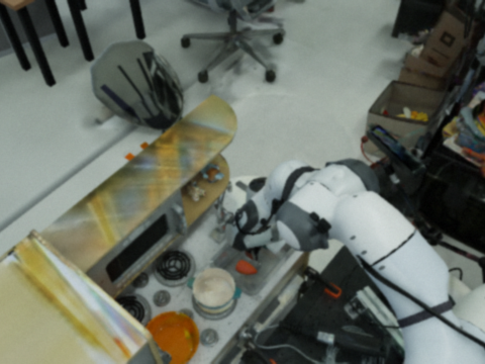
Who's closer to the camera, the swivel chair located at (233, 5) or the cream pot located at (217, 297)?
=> The cream pot is closer to the camera.
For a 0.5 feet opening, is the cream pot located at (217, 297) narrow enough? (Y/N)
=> Y
